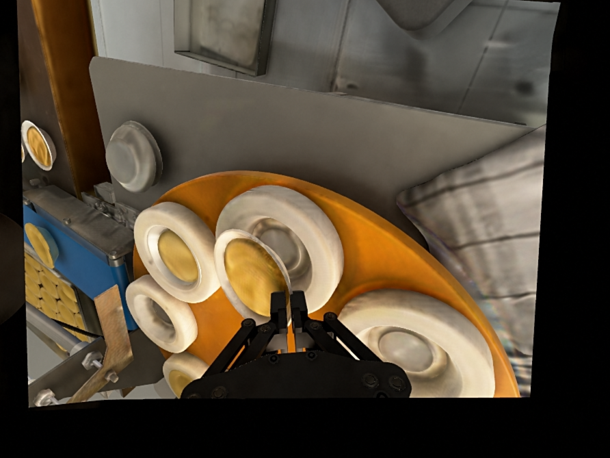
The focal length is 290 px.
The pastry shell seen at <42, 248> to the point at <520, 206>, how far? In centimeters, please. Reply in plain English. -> It comes to 61.4 cm.
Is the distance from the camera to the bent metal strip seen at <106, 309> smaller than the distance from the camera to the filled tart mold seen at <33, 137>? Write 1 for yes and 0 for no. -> 1
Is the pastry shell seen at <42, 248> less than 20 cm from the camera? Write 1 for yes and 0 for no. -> 0
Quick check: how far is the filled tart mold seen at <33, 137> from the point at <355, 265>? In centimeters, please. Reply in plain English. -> Somewhere around 52.0 cm.
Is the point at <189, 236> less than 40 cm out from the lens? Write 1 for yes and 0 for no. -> 1
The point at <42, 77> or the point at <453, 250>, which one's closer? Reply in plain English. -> I'd say the point at <453, 250>.
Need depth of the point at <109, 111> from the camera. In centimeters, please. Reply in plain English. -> It's about 33.8 cm away.
